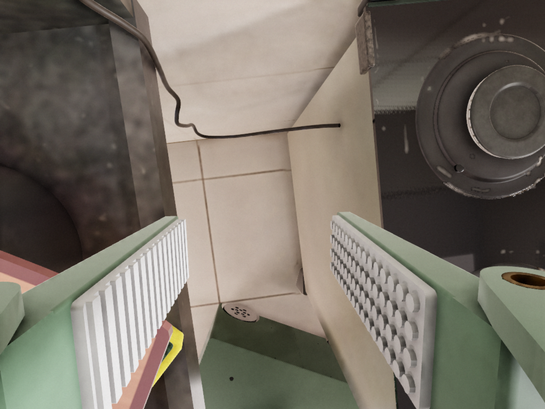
If I'm looking through this camera, how far away is the surface at 18,273 (centimetres)?
=> Its depth is about 17.1 centimeters.
How far does the surface at 120,293 lie from the point of view of this shot (centimetres)?
=> Roughly 6.1 centimeters.
Quick one: depth of the power cord at 119,22 (centimetres)?
=> About 24.6 centimeters.
What's the as-the-crow-flies distance from the surface at 18,273 to the power cord at 119,22 (centimetres)?
=> Looks like 19.2 centimeters.
Along the optical axis, what's the offset from the surface at 420,252 to the surface at 3,108 (centimetres)?
=> 20.9 centimeters more distance.
Between the surface at 3,108 and the surface at 420,252, how far is it (centimetres)?
=> Roughly 35.0 centimeters in a straight line.
Depth check: which is nearer the camera, the surface at 145,322 or the surface at 265,368?
=> The surface at 145,322 is nearer.
